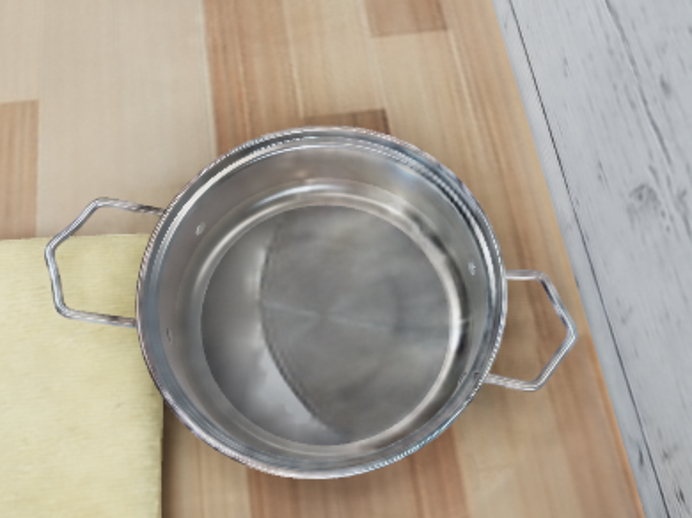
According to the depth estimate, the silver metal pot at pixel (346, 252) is 220 millimeters from the camera.
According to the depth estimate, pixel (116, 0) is 255 millimeters from the camera.
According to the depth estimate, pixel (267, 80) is 245 millimeters from the camera.
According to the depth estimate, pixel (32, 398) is 194 millimeters from the camera.
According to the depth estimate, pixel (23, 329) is 200 millimeters from the camera.
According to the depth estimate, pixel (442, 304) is 215 millimeters from the camera.
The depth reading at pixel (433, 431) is 173 millimeters.
